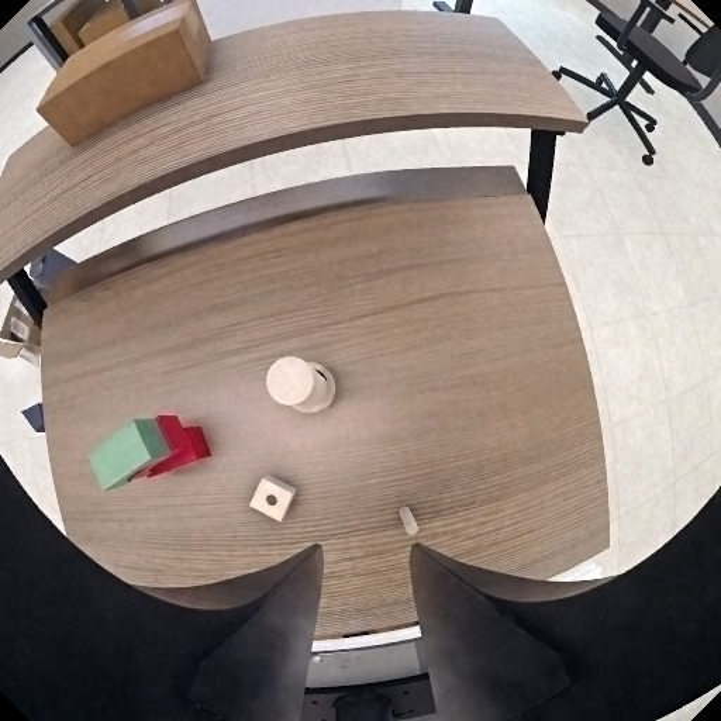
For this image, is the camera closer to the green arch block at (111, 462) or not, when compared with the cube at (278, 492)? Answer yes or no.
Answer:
Yes
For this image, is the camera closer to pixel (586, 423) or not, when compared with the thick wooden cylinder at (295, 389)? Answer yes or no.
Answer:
No
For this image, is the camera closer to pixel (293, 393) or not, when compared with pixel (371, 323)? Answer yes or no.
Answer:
Yes
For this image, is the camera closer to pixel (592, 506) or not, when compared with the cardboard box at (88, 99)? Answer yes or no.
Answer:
No
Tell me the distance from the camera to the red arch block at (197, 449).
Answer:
258 mm
